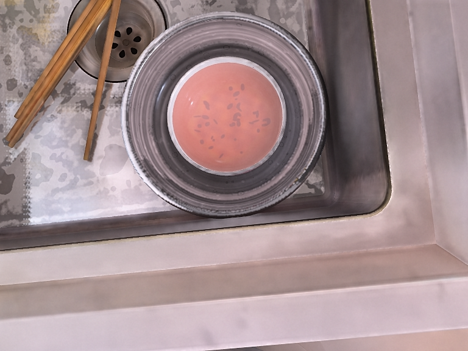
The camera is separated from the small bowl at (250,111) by 54.9 cm.
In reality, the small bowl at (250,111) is 11.8 cm wide.
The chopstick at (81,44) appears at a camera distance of 57.3 cm.
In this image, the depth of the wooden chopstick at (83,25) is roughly 57.4 cm.
